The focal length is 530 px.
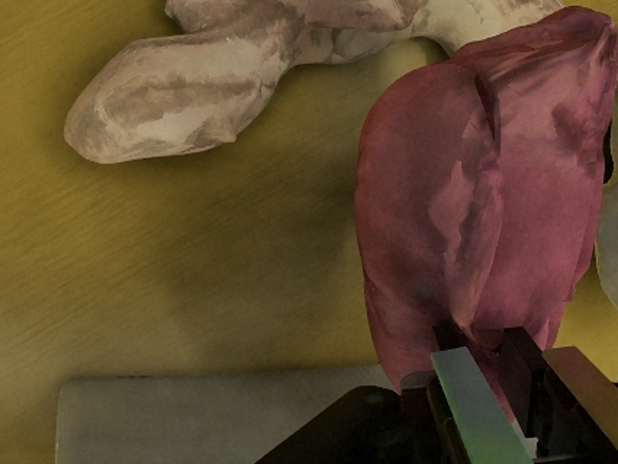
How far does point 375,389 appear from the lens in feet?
0.394

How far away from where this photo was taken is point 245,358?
312 mm

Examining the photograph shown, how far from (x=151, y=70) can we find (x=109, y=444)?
6.65 inches

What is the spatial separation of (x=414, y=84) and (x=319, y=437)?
100 mm

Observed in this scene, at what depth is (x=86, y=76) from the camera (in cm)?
21.7

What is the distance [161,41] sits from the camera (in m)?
0.198

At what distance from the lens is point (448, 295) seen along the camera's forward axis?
0.141 m

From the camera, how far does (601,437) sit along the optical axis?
8.2 cm

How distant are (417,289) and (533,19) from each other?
7.91 inches

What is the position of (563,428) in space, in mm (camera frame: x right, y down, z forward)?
(55, 44, 101)

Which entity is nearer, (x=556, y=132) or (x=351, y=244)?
(x=556, y=132)

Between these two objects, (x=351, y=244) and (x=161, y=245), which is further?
(x=351, y=244)

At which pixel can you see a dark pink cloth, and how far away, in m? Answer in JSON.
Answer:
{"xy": [453, 237], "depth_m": 0.135}

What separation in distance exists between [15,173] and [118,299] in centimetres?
8.5

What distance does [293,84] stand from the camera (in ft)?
0.848

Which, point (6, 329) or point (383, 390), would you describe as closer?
point (383, 390)

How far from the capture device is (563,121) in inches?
5.45

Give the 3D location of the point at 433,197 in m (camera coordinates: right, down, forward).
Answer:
(0.033, -0.009, 0.138)
